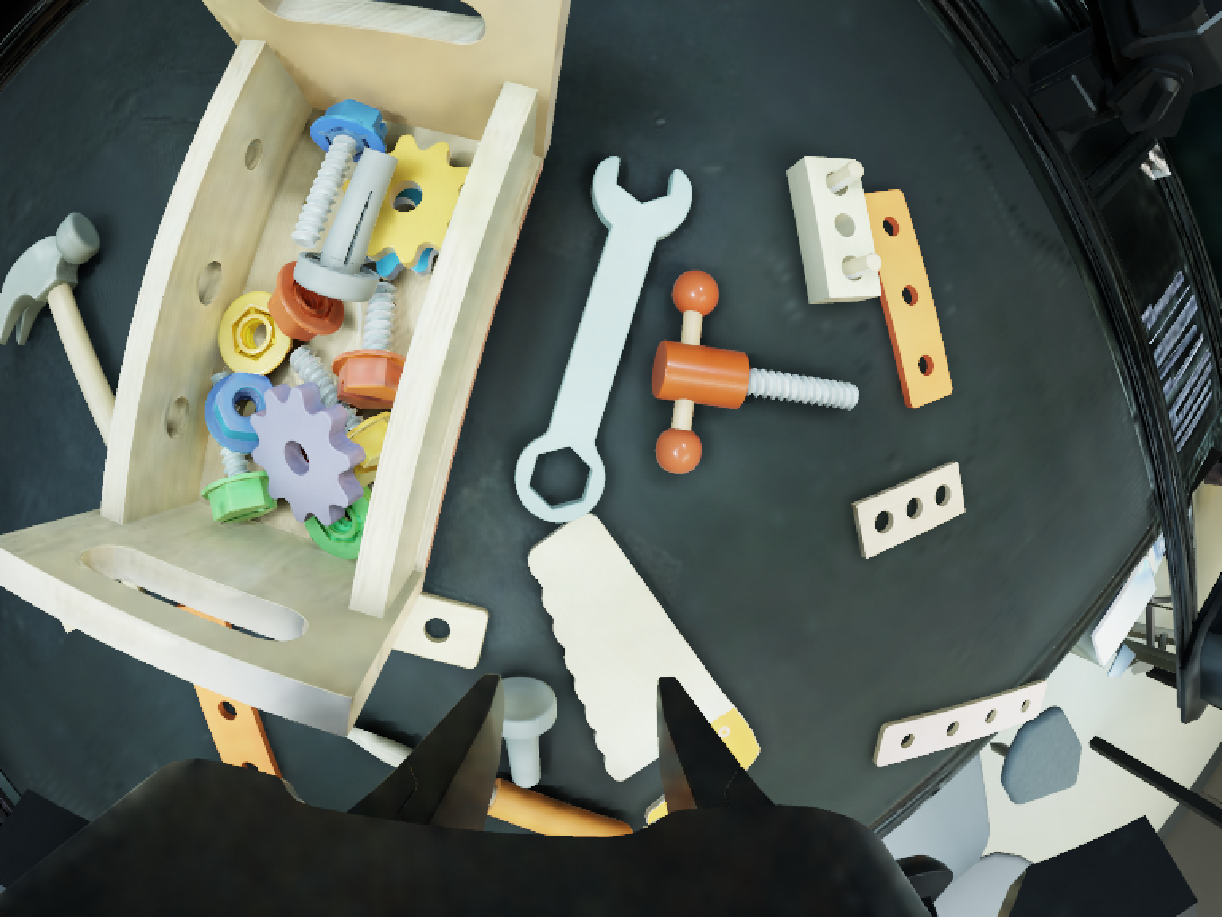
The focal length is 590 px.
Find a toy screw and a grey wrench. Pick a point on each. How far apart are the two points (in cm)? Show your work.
Toy screw: at (525, 694), depth: about 24.2 cm
Grey wrench: at (654, 222), depth: about 23.8 cm
Difference across the image: about 21.2 cm
Depth difference = 24.2 - 23.8 = 0.4 cm
Straight-line distance = sqrt(difference across the image^2 + depth difference^2) = sqrt(21.2^2 + 0.4^2) = 21.2 cm
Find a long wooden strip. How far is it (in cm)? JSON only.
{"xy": [920, 742], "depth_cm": 29.6}
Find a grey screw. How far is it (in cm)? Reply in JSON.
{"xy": [357, 217], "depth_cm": 18.5}
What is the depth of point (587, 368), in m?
0.240
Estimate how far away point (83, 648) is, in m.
0.220
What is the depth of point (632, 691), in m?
0.261
